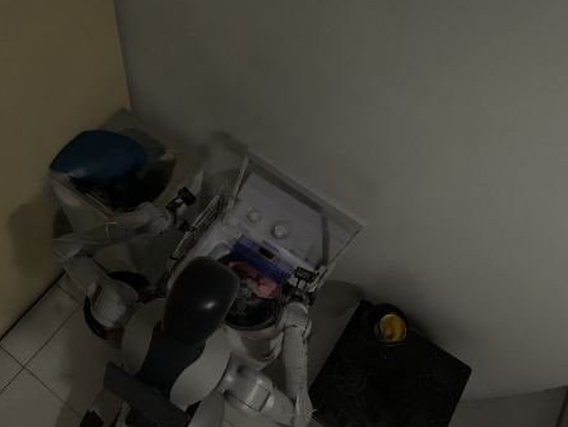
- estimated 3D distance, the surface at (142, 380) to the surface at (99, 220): 3.2 feet
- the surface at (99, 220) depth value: 6.1 feet
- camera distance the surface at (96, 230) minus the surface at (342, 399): -1.3 feet
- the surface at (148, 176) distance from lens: 6.7 feet
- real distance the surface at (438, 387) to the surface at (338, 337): 1.4 feet
